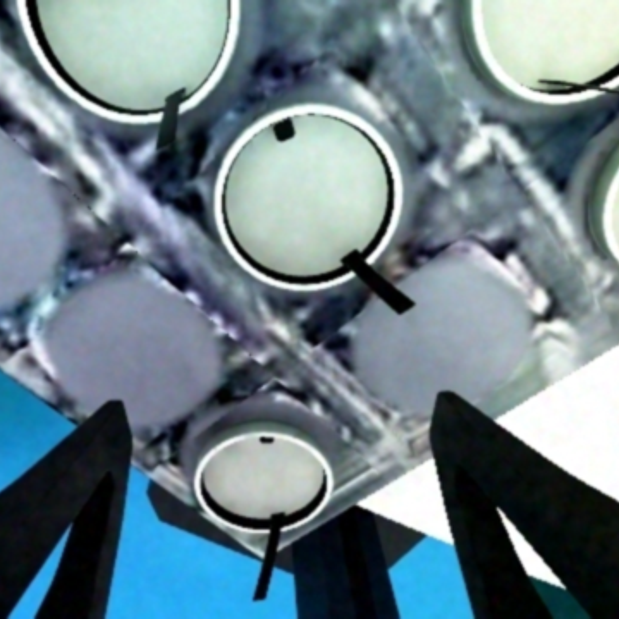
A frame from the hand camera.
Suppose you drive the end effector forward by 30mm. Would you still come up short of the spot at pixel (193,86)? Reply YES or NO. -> YES
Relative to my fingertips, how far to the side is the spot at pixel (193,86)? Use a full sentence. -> Measured sideways from the fingers, the position of the spot at pixel (193,86) is 20mm to the left.
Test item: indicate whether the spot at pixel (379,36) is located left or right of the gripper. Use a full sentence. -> Measured against the claw, the spot at pixel (379,36) lies right.
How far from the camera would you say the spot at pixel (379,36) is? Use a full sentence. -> The distance between the camera and the spot at pixel (379,36) comes out to 114mm.
